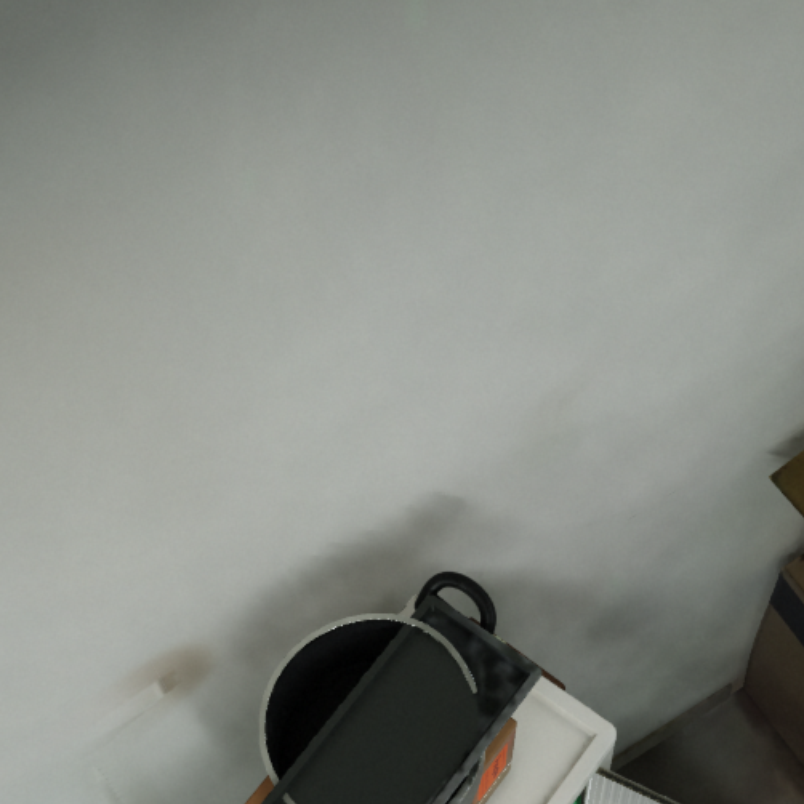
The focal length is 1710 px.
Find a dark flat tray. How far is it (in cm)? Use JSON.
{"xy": [370, 791], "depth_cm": 170.4}
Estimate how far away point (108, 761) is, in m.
2.021
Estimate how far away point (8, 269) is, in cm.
122.3
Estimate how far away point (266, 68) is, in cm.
121.0
